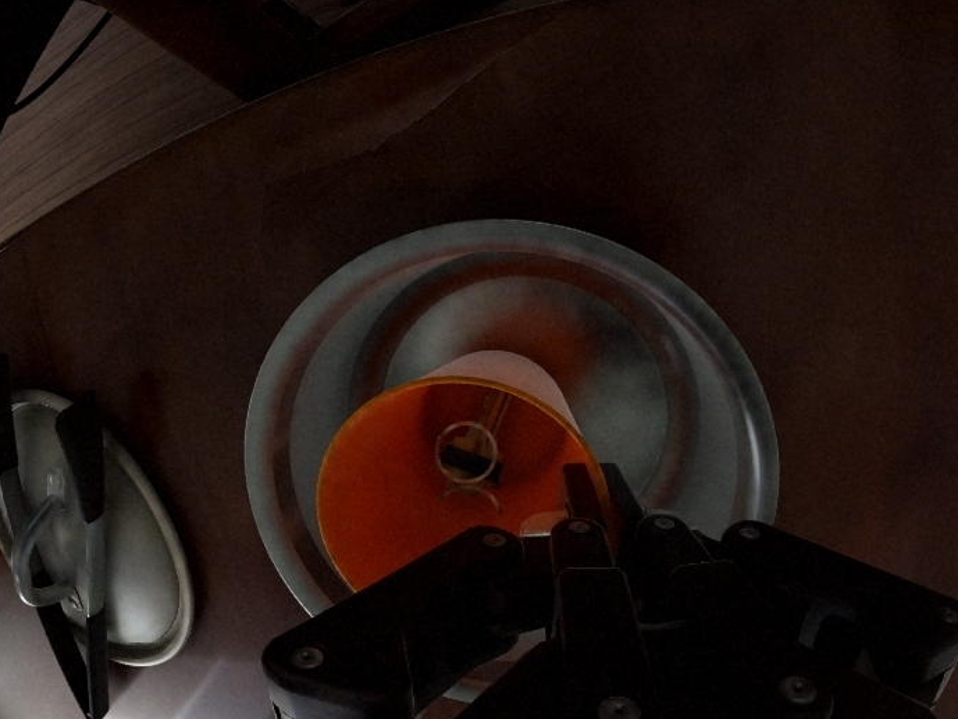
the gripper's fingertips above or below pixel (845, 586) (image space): above
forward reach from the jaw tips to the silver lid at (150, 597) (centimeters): 9.0
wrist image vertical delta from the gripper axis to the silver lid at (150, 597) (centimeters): 12.2 down
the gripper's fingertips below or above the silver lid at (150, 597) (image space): above
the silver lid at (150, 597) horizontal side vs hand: left
